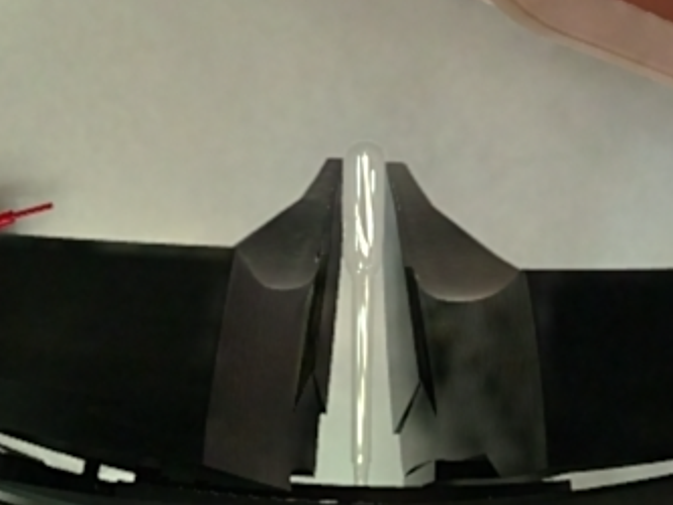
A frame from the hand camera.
I want to know how far the point at [653, 493] is from the camera. Answer in centimeters. Answer in JSON. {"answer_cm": 2.8}
Find the distance between the point at [77, 245] and the camera. Answer in centimeters. Answer in JSON. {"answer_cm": 3.6}
Find how much deeper the point at [637, 106] is than the point at [300, 217] in this image. Answer in centimeters. Answer in JSON. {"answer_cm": 14.4}
How far does the point at [360, 118] lie from the point of view of this shot in centimeters? Answer in JSON. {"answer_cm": 24.9}
I'd like the distance from the camera to the point at [203, 11]. Answer in centimeters. Answer in JSON. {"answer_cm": 23.3}
How far are the point at [637, 106] and the point at [653, 493] from each other in centimeters? Answer in JSON. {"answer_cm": 26.6}
